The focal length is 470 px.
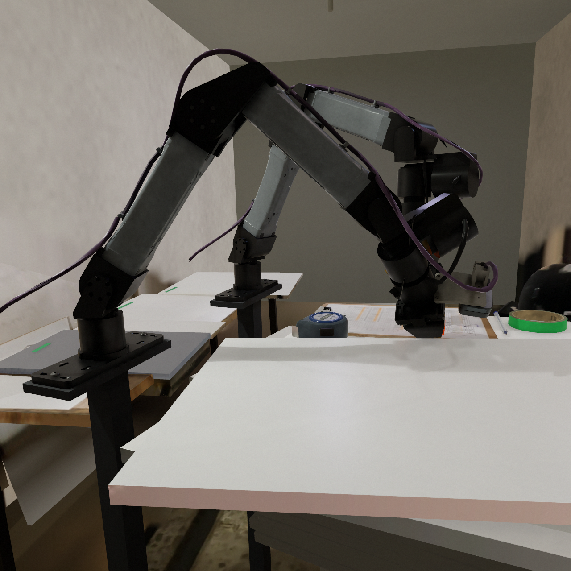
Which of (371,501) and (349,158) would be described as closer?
(371,501)

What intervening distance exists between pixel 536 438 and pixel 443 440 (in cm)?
8.2

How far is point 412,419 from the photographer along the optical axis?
457 mm

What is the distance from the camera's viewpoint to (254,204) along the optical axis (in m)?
1.016

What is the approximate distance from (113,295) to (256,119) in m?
0.299

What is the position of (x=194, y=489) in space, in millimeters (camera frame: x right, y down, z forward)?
(-69, 155, 360)

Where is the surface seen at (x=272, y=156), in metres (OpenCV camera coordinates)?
(-0.026, -0.260, 0.956)

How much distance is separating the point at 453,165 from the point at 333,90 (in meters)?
0.273

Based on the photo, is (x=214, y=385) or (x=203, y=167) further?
(x=203, y=167)

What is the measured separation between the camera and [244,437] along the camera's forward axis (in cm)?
43.4

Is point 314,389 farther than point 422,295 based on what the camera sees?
No

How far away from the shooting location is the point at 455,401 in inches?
19.45

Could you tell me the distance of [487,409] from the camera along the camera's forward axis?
18.64 inches

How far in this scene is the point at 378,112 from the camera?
31.45 inches

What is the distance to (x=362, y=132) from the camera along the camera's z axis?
2.707ft

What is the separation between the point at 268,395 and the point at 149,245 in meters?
0.263

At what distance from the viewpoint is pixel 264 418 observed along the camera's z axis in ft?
1.541
